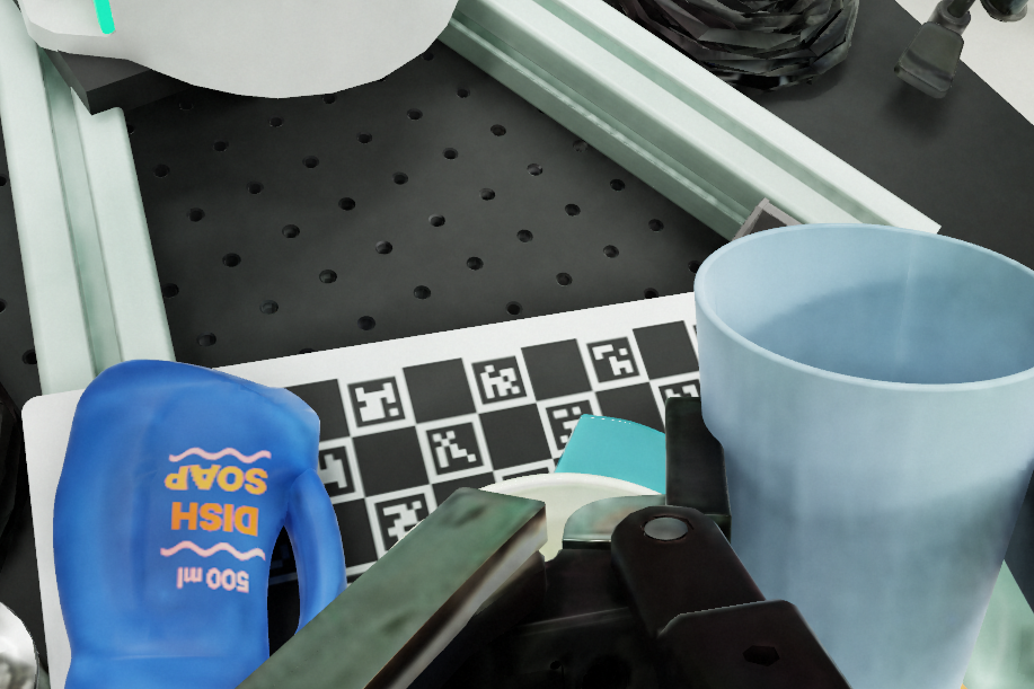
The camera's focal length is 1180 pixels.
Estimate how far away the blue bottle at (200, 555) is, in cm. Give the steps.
Real size ≈ 7.1 cm
Edges: (54, 567), (342, 544)
Apparent size = sqrt((342 - 54)^2 + (567 - 544)^2) = 289 px
Depth = focal length * real size / apparent size = 1180 * 7.1 / 289 = 29.0 cm
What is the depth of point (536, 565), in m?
0.118
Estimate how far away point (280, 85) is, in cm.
42.0
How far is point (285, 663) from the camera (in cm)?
9.7
